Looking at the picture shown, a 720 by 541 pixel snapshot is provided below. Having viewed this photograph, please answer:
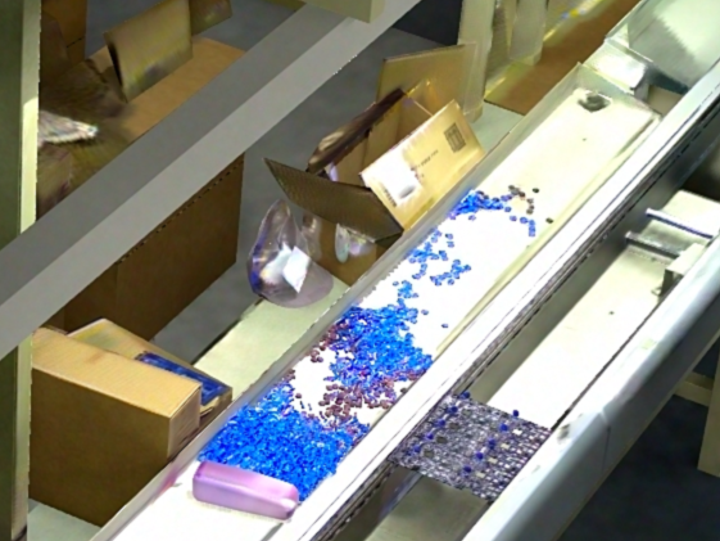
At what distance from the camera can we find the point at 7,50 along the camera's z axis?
3896mm

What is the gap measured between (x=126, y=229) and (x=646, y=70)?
2417mm

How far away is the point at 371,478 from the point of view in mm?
4427

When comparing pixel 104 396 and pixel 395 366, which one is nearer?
pixel 104 396

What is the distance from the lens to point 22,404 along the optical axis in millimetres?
4226

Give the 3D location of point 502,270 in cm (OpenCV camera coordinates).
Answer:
(23.9, 0.0, 491.4)

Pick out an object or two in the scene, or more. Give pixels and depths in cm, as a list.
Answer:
- conveyor rail (638, 387): 470.7 cm
- circuit board panel (484, 429): 455.1 cm

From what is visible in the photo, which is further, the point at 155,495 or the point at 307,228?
the point at 307,228

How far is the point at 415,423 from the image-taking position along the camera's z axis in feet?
14.873

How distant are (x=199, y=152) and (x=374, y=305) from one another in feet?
4.843

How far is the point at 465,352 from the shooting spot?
470.2 cm

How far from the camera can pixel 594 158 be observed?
5240mm

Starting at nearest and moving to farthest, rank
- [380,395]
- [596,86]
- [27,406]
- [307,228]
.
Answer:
[27,406]
[380,395]
[307,228]
[596,86]

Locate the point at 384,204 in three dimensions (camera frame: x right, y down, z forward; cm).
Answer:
(4.0, -10.9, 486.5)

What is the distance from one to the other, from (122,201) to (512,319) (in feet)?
5.459

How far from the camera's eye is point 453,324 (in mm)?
4769

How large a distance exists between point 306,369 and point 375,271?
26.8cm

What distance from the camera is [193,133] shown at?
334.9cm
